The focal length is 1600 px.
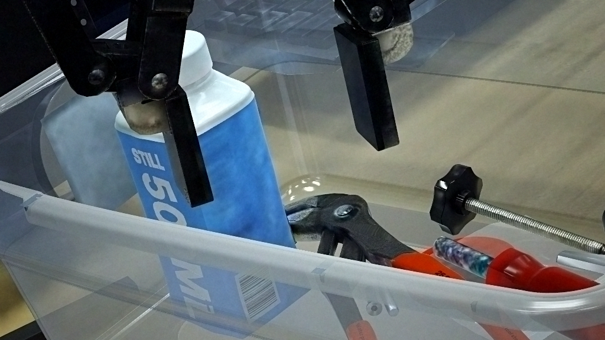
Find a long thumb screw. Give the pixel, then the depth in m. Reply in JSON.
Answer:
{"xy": [458, 192], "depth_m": 0.833}

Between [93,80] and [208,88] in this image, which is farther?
[208,88]

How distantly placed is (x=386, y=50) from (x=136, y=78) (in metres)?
0.08

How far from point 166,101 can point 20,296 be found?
0.46 m

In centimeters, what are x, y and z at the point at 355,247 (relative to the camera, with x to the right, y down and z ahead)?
(2.8, 4.0, 83.2)

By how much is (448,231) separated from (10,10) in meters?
0.27

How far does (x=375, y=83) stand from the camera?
48.6 centimetres

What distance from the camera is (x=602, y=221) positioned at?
774 mm

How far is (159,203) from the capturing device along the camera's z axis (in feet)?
2.58

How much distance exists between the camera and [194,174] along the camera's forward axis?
47.9 centimetres

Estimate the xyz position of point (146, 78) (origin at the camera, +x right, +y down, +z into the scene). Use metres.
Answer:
(-0.045, -0.026, 0.461)

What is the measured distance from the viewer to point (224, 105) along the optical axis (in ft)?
2.50

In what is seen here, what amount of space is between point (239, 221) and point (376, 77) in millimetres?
304

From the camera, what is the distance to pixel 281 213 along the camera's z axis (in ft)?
2.63

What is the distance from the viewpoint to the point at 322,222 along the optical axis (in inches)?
33.78

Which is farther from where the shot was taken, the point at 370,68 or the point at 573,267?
the point at 573,267

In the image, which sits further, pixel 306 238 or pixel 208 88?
pixel 306 238

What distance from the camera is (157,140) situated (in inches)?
29.79
